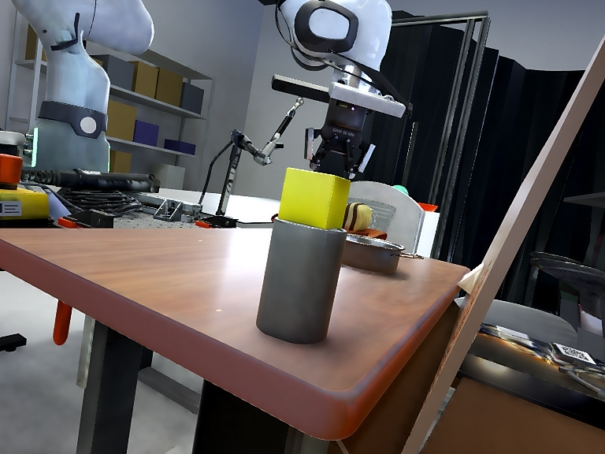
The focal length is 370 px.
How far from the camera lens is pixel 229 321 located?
21.6cm

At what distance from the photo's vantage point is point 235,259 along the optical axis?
0.38 m

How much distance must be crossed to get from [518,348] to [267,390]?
560 mm

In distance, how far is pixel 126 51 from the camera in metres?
0.81

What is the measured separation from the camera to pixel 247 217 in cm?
124.9

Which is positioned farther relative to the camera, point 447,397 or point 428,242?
point 428,242

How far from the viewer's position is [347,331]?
0.24 metres

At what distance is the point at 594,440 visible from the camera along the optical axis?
1.353 ft

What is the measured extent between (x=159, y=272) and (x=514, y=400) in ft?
1.50

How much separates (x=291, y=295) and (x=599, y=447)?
1.406 ft

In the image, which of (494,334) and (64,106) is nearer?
(494,334)

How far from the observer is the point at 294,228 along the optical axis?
19.9cm

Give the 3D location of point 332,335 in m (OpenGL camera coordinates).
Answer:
(0.018, -0.065, -0.225)

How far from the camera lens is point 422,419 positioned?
0.384ft

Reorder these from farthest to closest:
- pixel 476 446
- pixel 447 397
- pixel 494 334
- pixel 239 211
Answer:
pixel 239 211 → pixel 447 397 → pixel 494 334 → pixel 476 446

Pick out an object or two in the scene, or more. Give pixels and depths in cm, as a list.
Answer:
- metal pot (364, 259): 44.5 cm
- yellow cube (301, 192): 20.1 cm
- grey cylinder (309, 271): 19.8 cm

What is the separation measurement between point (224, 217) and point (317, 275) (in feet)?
1.84

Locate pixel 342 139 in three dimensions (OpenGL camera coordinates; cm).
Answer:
(7.8, 17.1, -73.5)
